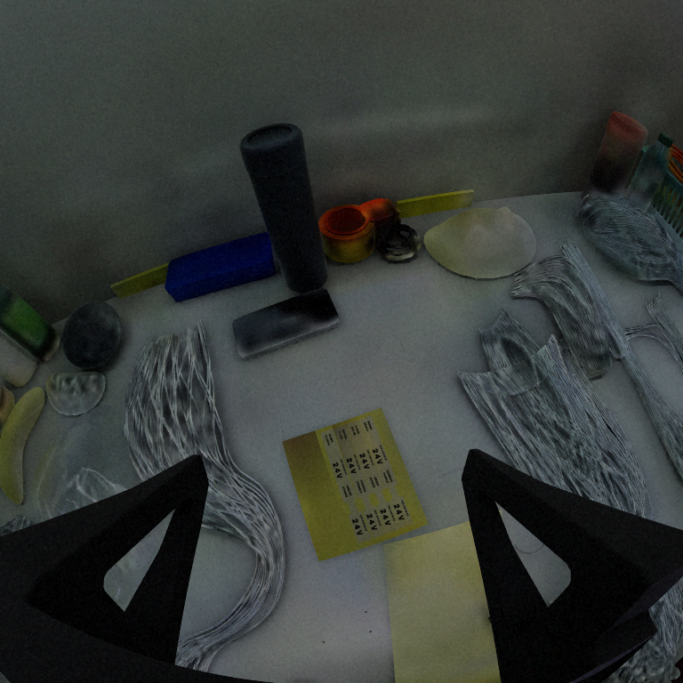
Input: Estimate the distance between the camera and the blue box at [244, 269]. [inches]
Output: The camera is separated from the blue box at [244, 269] by 19.1 inches.
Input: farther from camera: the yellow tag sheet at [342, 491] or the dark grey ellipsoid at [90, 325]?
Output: Between the dark grey ellipsoid at [90, 325] and the yellow tag sheet at [342, 491], the one that lies farther from the camera is the dark grey ellipsoid.
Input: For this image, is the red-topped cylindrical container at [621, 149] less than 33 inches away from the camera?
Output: yes
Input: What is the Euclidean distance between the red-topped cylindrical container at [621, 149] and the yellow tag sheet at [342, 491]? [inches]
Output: As the crow flies, the red-topped cylindrical container at [621, 149] to the yellow tag sheet at [342, 491] is 28.4 inches.
